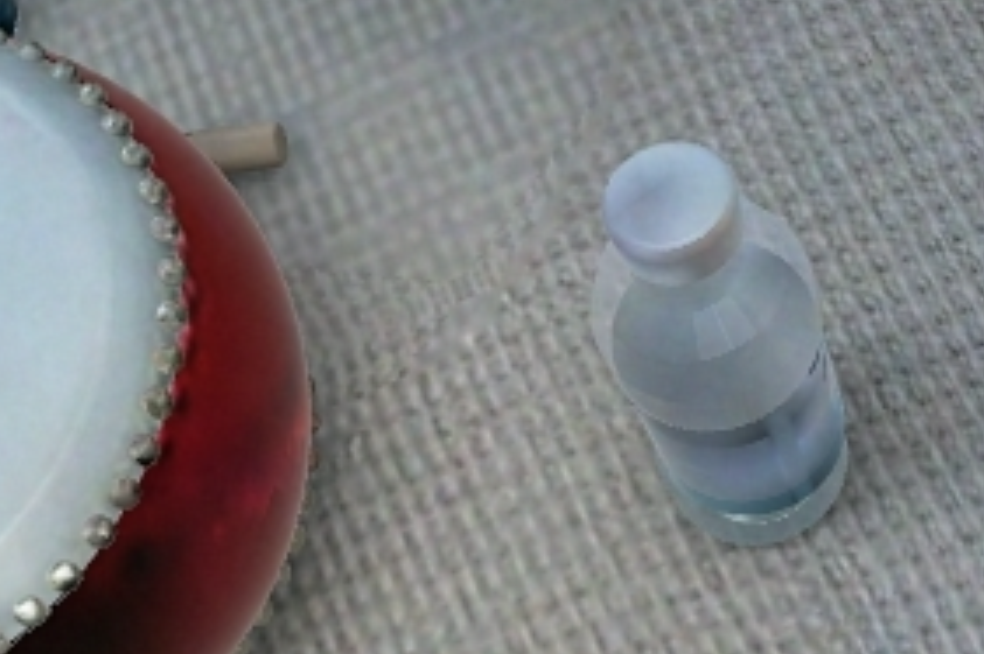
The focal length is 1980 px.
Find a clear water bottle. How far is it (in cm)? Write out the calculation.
Location: (716, 445)
Edge pixels: (637, 412), (825, 346)
Size in the image = √((825 − 637)² + (412 − 346)²) = 199 px
Physical size ≈ 5.0 cm
Depth = focal length × physical size ÷ size in the image = 1980 × 5.0 ÷ 199 = 49.7 cm
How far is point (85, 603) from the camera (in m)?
0.524
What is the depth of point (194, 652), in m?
0.565
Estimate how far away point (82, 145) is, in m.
0.549
